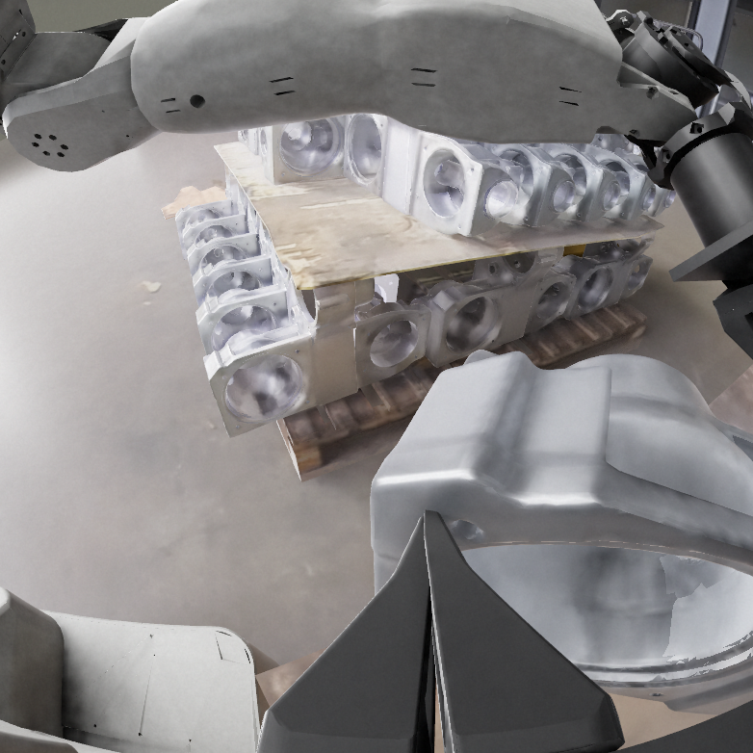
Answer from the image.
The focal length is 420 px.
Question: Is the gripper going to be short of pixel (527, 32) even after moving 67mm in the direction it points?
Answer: yep

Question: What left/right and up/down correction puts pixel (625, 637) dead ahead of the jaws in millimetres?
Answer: right: 108, down: 123

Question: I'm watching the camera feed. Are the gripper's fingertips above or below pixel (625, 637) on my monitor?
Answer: above

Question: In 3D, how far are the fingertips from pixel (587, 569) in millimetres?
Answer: 158

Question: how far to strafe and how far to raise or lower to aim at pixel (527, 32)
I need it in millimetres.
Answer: right: 47, up: 168

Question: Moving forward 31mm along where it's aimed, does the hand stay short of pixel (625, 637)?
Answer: nope

